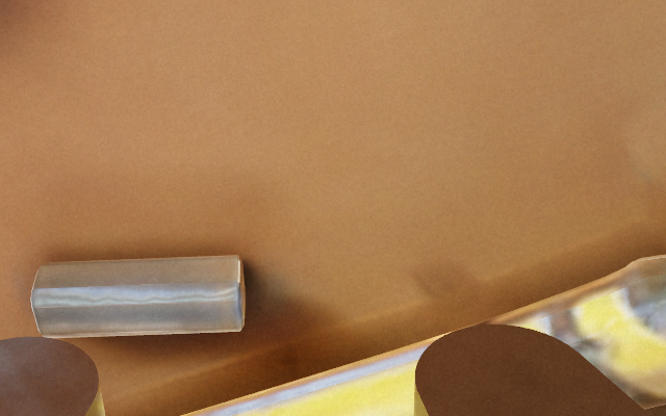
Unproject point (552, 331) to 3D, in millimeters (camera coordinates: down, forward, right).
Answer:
(24, 200, 43)

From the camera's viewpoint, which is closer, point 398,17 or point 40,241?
point 398,17

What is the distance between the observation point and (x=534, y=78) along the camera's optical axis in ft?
0.599

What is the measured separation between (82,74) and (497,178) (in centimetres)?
8.0

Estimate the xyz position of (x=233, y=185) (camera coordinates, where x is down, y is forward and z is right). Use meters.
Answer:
(-0.004, 0.195, -0.019)

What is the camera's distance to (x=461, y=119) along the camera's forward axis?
0.615 ft

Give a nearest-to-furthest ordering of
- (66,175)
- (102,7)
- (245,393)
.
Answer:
1. (102,7)
2. (66,175)
3. (245,393)

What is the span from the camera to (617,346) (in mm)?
195

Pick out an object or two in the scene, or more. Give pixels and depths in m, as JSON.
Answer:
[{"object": "short grey metal cylinder", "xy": [55, 300], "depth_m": 0.196}]

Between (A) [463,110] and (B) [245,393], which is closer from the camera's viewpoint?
(A) [463,110]

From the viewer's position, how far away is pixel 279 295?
0.701 ft

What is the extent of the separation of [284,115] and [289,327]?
0.179 ft

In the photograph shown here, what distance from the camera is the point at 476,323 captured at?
0.212m

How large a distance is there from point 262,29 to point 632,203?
81 millimetres

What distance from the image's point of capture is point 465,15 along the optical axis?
17.4 cm

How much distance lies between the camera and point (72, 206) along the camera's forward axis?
0.197m

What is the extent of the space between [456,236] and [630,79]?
46 mm

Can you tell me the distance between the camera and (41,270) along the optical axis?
0.201 meters
